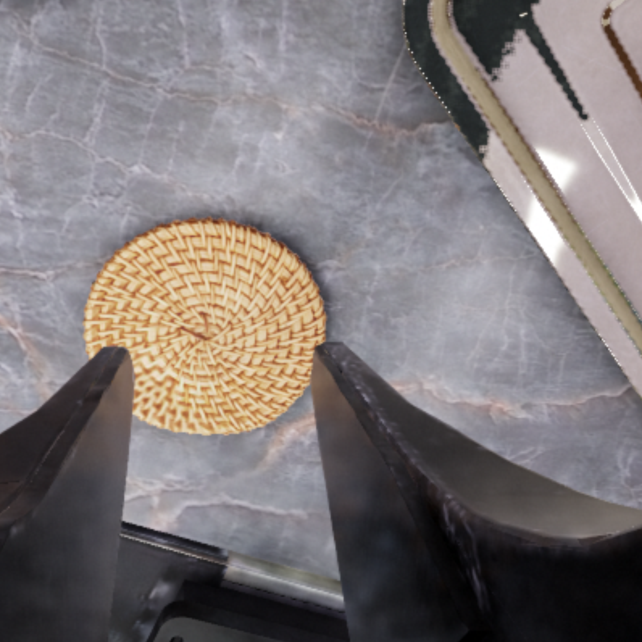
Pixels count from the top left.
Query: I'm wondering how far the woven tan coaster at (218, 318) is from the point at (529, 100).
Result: 148 millimeters
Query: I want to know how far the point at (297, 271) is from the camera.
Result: 300 millimeters
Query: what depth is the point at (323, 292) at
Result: 314 millimeters
